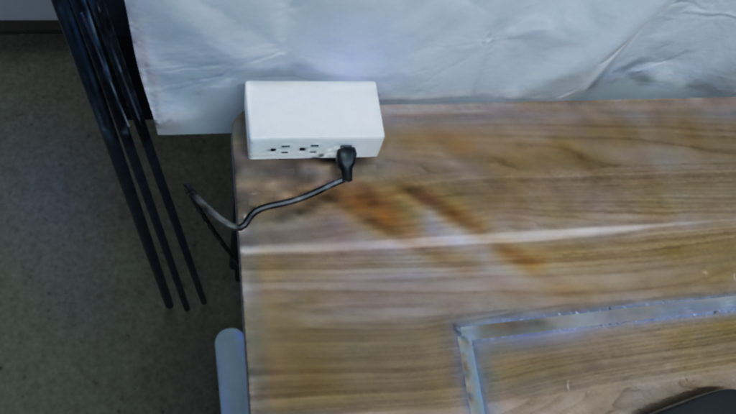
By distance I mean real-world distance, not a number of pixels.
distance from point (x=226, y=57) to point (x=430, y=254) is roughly 28.9 centimeters
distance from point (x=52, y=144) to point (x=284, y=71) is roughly 107.8 centimeters
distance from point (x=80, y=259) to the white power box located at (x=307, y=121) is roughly 100.0 centimeters
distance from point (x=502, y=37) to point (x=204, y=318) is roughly 102.3 centimeters
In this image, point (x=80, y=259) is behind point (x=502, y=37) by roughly 79.4 centimeters.
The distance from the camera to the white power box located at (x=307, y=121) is 74.1 centimeters.
